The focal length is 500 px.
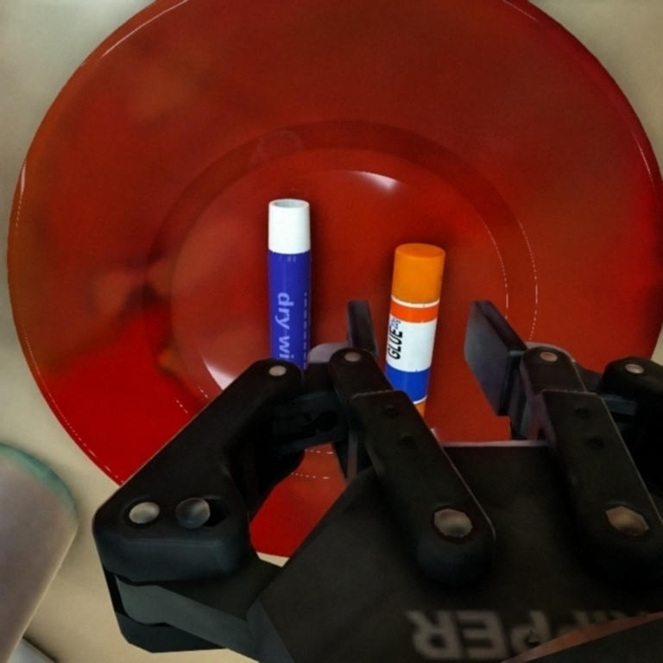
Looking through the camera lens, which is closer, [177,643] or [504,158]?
[177,643]

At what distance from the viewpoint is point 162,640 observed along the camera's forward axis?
83mm

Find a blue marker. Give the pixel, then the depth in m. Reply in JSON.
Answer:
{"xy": [297, 267], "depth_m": 0.193}

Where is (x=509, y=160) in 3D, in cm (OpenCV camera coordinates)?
(6.5, -6.3, 18.3)

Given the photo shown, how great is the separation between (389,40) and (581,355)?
149mm

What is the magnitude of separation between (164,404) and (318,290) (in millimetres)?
90

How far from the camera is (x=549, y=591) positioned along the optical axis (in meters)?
0.069

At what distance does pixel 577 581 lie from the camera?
7.1 centimetres

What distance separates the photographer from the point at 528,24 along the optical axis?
15.6cm

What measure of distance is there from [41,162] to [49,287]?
0.159 ft

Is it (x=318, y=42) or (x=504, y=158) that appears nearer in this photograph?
(x=318, y=42)

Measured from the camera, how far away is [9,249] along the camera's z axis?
0.187 meters

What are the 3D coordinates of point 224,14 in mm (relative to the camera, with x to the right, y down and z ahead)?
(-33, -99, 155)

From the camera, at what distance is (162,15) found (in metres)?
0.154

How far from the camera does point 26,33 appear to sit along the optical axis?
0.176m

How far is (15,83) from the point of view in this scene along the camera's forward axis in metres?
0.184

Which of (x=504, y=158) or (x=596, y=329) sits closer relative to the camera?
(x=504, y=158)

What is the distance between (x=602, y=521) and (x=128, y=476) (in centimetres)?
22.0
